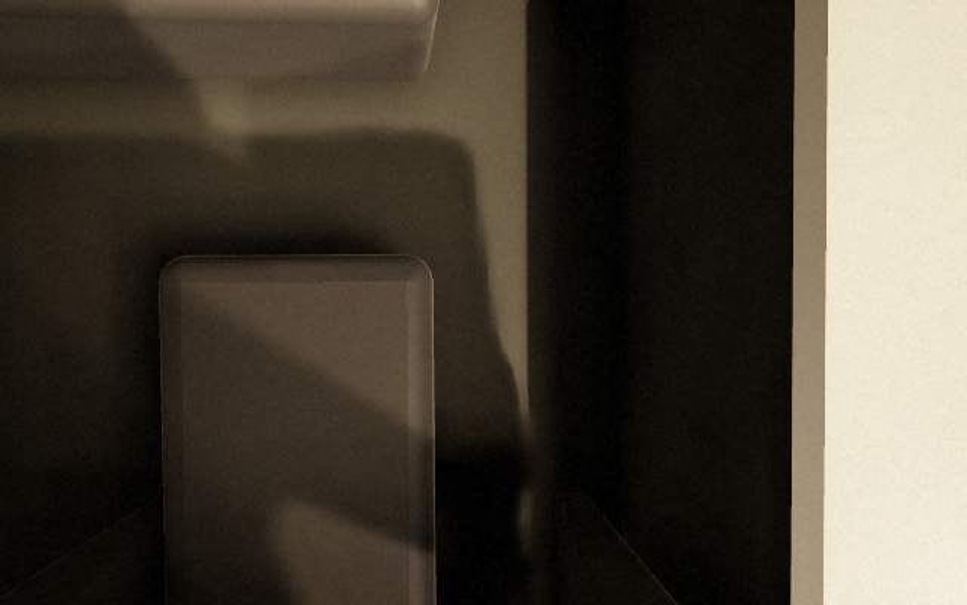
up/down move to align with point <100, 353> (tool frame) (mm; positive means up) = 14
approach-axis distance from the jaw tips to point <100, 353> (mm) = 22
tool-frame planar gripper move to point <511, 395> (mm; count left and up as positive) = (-18, 5)
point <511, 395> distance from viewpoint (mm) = 134
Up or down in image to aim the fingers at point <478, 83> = up
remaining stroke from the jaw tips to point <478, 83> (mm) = 44
